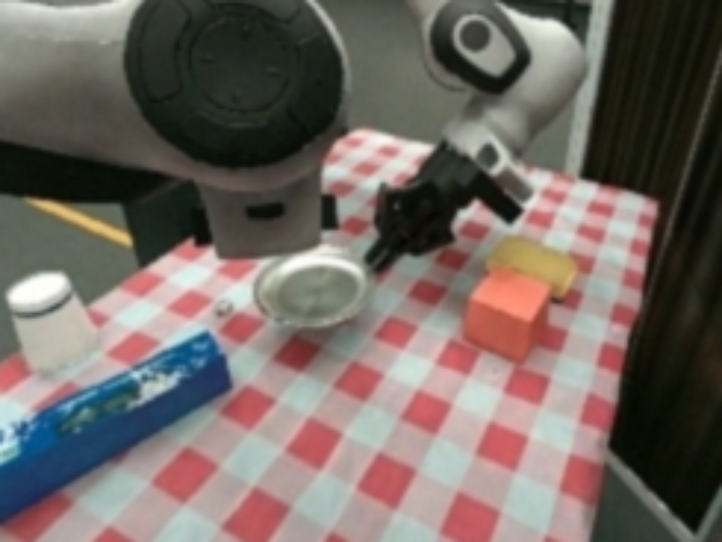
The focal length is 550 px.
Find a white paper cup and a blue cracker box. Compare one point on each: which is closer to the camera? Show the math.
White paper cup: pixel (69, 328), depth ≈ 57.5 cm
Blue cracker box: pixel (16, 484), depth ≈ 44.3 cm
Depths: 44.3 < 57.5
Closer to the camera: blue cracker box
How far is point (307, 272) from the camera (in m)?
0.662
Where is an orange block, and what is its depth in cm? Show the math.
Location: (517, 328)
Edges: (493, 353), (522, 274)
Size in pixels = √((522 − 493)² + (353 − 274)²) = 84 px
True size ≈ 9.4 cm
Distance from the camera = focal length × true size / size in pixels = 550 × 9.4 / 84 = 61.5 cm
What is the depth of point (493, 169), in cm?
56.0
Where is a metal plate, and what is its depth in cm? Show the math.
Location: (316, 296)
Edges: (256, 305), (371, 271)
Size in pixels = √((371 − 256)² + (305 − 271)²) = 120 px
True size ≈ 13.4 cm
Distance from the camera = focal length × true size / size in pixels = 550 × 13.4 / 120 = 61.4 cm
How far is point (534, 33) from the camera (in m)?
0.588
